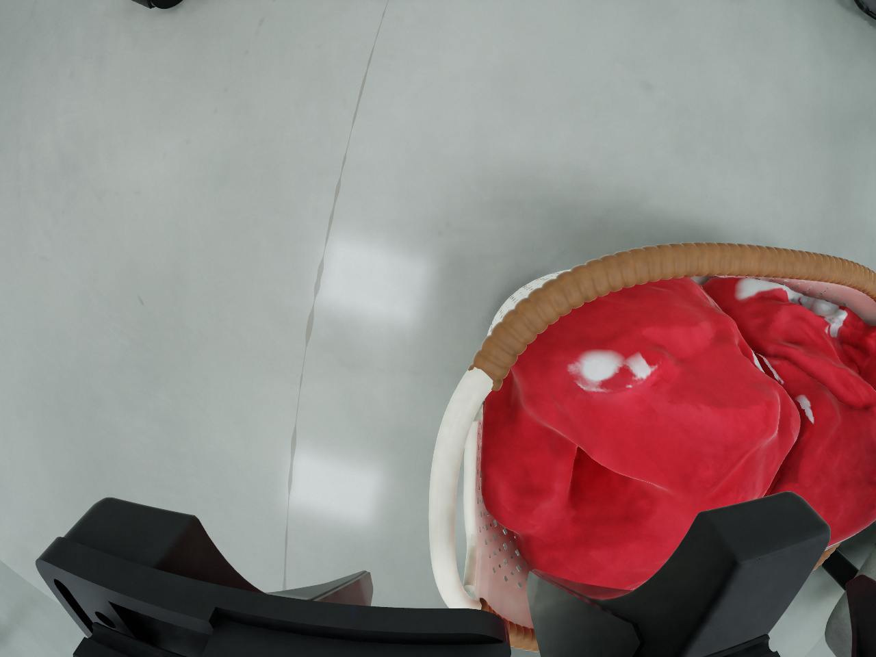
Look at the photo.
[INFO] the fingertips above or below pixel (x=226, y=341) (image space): Below.
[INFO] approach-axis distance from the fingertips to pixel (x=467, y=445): 3 inches.
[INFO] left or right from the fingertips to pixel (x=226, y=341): Left.
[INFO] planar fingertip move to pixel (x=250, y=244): Left by 6 inches, up by 4 inches.
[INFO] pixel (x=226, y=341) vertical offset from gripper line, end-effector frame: Up by 1 inch.
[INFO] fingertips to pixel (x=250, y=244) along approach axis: 7 inches.
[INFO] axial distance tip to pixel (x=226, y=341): 7 inches.
